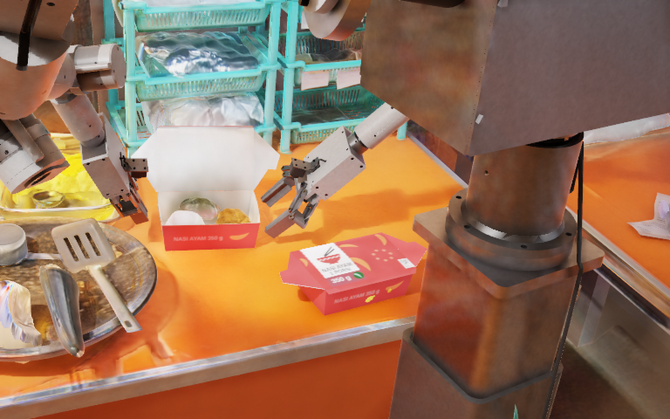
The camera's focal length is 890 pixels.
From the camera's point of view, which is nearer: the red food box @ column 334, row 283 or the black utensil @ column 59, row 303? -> the black utensil
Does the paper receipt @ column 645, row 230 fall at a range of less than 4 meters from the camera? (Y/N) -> Y
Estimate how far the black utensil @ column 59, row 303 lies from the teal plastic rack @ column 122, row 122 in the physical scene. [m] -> around 0.74 meters
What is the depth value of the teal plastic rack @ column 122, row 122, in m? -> around 1.84 meters
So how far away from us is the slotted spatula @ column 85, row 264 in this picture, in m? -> around 1.38 meters
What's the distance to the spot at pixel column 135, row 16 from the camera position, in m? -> around 1.58 meters
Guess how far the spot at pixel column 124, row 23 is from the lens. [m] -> around 1.57 meters
